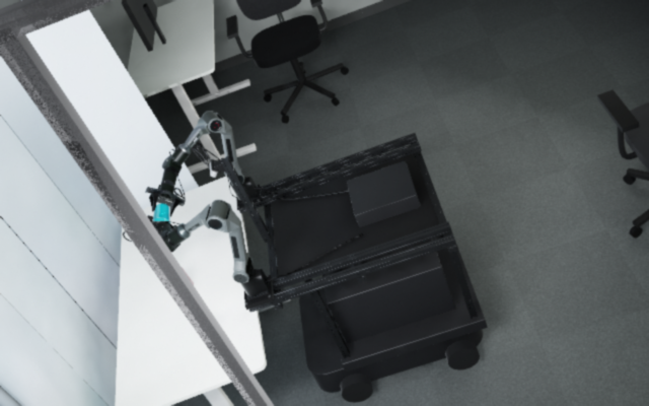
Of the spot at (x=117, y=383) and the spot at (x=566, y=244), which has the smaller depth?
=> spot at (x=117, y=383)
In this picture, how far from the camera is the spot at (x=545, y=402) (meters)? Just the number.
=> 3.13
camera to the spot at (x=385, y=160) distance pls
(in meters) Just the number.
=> 3.32
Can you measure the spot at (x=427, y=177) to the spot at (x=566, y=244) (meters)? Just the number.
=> 0.95
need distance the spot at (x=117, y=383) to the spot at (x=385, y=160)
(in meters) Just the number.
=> 1.43
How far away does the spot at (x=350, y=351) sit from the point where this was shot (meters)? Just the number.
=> 3.33
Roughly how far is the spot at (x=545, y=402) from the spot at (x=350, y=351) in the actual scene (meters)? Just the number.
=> 0.83
